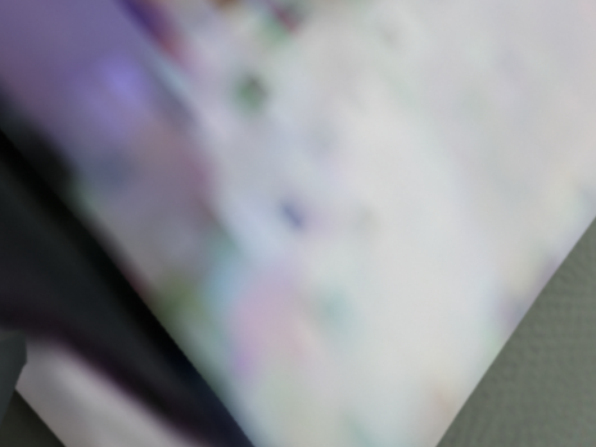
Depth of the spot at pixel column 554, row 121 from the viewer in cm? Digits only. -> 16.4
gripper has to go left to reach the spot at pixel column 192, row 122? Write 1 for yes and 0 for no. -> 1
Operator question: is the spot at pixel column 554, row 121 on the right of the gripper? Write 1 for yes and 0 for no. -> 1
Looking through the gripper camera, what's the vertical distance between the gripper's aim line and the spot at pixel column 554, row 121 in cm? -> 2.7 up
